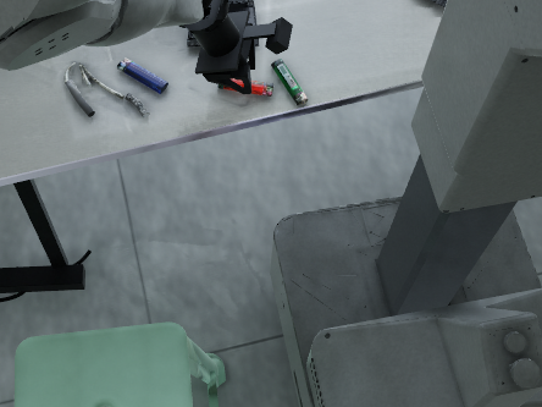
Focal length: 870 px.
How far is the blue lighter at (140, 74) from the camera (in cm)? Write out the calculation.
Physical span ≈ 8.7 cm
Opposite edges: (119, 62), (165, 89)
Span in pixels = √((165 - 119)² + (89 - 62)²) = 53 px
Distance = focal length · physical span / span in pixels = 870 · 8.7 / 53 = 142.8 cm
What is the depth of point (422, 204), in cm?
136.5
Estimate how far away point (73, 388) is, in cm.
139.0
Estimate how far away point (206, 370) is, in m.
1.701
